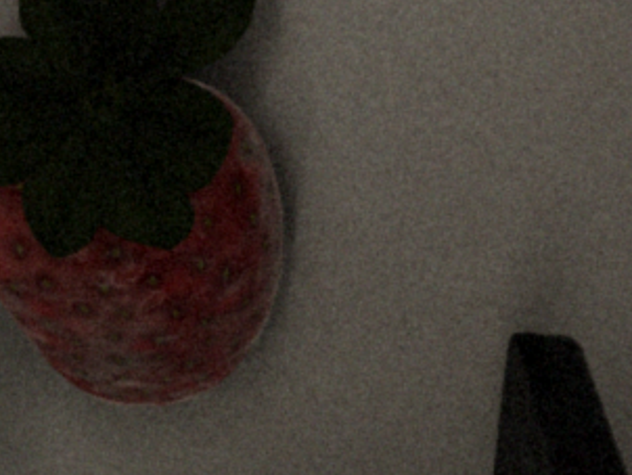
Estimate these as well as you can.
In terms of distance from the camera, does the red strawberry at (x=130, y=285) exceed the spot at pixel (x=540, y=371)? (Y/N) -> Y
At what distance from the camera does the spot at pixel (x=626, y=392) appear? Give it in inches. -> Somewhere near 9.3 inches.
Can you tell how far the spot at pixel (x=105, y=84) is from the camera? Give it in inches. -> Estimated at 7.1 inches.
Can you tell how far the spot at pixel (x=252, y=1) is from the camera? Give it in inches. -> 7.3 inches.
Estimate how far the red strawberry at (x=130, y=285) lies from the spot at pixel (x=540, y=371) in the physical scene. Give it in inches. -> It comes to 2.7 inches.
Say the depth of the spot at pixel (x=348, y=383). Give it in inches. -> The camera is 9.3 inches from the spot at pixel (x=348, y=383).
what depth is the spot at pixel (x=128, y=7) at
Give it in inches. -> 7.2 inches, roughly.
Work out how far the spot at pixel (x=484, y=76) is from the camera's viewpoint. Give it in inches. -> It's 8.4 inches away.
